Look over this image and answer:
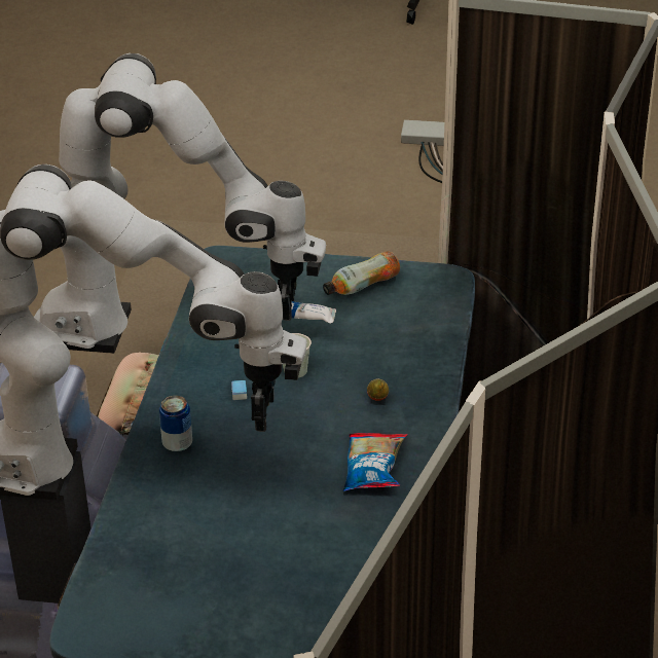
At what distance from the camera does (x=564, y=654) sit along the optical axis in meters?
3.212

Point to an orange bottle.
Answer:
(382, 270)

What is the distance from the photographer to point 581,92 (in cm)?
374.2

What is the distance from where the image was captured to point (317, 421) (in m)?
3.631

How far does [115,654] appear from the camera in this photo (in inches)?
122.07

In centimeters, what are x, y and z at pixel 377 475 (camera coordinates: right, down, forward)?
(10.2, 30.5, 343.4)

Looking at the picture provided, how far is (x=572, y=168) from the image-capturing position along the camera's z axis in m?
3.870

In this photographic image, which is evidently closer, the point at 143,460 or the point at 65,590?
the point at 65,590

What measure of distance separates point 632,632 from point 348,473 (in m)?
0.664

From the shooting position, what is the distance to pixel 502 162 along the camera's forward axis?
391.5cm

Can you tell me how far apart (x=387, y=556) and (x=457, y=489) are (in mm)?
312

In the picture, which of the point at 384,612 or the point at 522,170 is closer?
the point at 384,612

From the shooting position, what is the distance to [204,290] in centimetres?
319.4

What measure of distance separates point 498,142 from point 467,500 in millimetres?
1426

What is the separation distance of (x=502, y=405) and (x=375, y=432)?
98.2 centimetres

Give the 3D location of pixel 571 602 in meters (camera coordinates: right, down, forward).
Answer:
(0.462, 0.523, 3.146)

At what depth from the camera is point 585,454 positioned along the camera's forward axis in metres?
2.967
